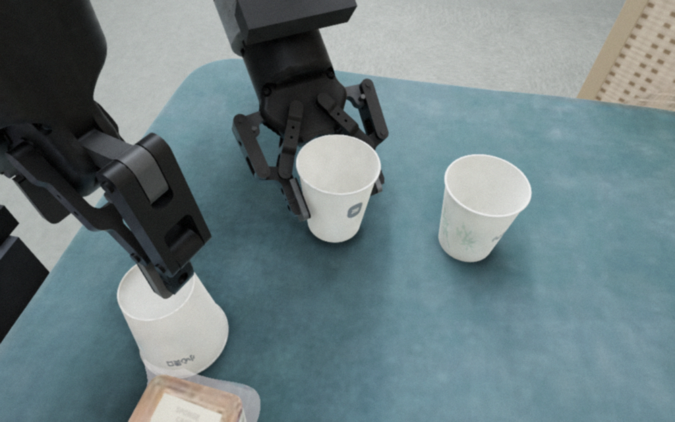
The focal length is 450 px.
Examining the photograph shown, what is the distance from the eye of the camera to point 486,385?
0.357m

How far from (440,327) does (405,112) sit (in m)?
0.291

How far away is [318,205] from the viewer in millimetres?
387

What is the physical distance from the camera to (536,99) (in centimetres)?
59.5

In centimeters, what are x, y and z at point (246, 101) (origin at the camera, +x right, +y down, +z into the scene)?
(-11.6, -14.1, 58.1)

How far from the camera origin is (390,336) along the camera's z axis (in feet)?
1.252

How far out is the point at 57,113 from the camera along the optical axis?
0.156m

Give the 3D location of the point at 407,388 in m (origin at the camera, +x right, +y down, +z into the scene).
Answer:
(0.055, 0.139, 0.354)

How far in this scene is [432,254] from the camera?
1.430ft

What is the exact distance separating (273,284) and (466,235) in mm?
177

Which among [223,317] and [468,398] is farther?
[223,317]

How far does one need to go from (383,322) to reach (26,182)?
27.7 cm

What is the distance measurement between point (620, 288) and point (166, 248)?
407 mm

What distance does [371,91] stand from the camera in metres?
0.426

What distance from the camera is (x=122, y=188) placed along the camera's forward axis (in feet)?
0.504

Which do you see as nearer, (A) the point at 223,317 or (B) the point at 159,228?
(B) the point at 159,228

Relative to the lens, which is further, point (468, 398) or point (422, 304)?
point (422, 304)
